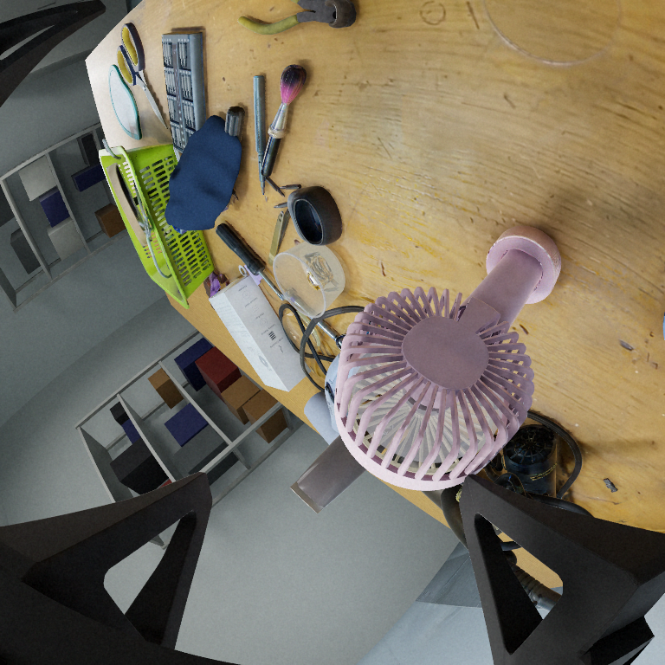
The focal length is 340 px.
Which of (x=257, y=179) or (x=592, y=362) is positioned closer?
(x=592, y=362)

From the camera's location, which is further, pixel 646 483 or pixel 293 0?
pixel 646 483

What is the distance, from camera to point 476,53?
11.8 centimetres

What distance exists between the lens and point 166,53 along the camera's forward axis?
0.793ft

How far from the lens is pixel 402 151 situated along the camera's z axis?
0.19 meters

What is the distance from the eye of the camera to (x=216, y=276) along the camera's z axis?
1.711 feet

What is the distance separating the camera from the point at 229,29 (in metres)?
0.20

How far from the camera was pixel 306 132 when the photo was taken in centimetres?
22.9

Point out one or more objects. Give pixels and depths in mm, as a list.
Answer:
- pink handheld fan (436, 370): 98 mm
- dark blue cloth (211, 179): 299 mm
- white cardboard box (229, 305): 425 mm
- clear plastic cup (285, 272): 328 mm
- green plastic basket (139, 158): 336 mm
- teal rimmed white slab (124, 104): 402 mm

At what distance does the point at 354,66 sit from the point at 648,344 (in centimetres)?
24.7

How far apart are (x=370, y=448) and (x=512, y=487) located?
0.568 ft

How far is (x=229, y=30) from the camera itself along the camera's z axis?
19.8 centimetres

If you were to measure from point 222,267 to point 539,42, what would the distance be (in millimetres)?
483

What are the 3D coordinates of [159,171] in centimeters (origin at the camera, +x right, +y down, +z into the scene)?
(-22.8, -21.3, 36.9)

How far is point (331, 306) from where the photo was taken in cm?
35.2

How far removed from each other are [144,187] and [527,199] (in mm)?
419

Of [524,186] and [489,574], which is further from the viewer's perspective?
[524,186]

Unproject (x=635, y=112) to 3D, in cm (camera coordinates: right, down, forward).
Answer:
(13.5, -9.8, 8.3)
